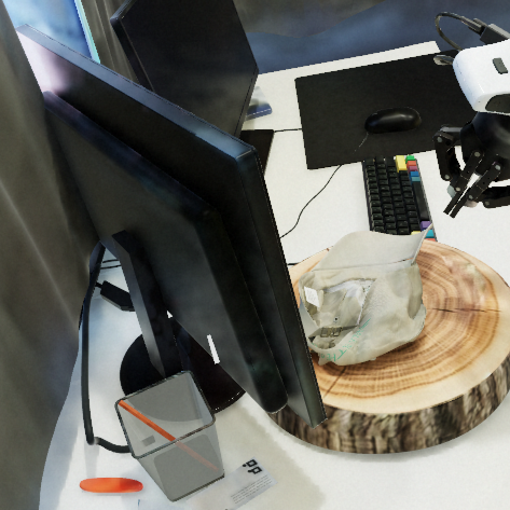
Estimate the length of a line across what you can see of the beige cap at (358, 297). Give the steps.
Real span ≈ 15.0 cm
Edge pixels: (299, 303), (422, 291)
Span in pixels = √((422 − 299)² + (303 − 291)²) = 124 px
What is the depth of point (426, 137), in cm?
133.2
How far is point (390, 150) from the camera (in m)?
1.31
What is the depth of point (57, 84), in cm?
85.0
